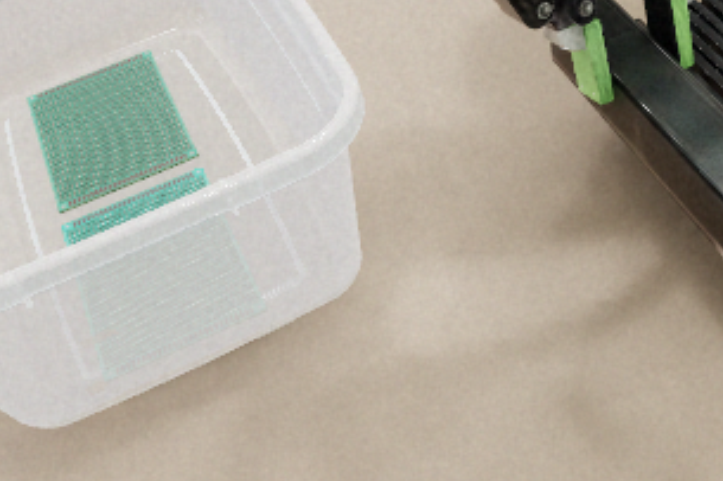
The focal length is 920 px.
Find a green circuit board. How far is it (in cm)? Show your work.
Pixel: (86, 138)
Endpoints: (42, 156), (173, 102)
Span in the image = sqrt((173 - 42)^2 + (156 - 102)^2) = 142 px
Actual span ≈ 8.0 cm
Distance from the camera = focal length * actual span / span in the image = 920 * 8.0 / 142 = 51.8 cm
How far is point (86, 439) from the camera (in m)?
0.410
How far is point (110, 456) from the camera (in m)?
0.403
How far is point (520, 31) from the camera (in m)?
0.549
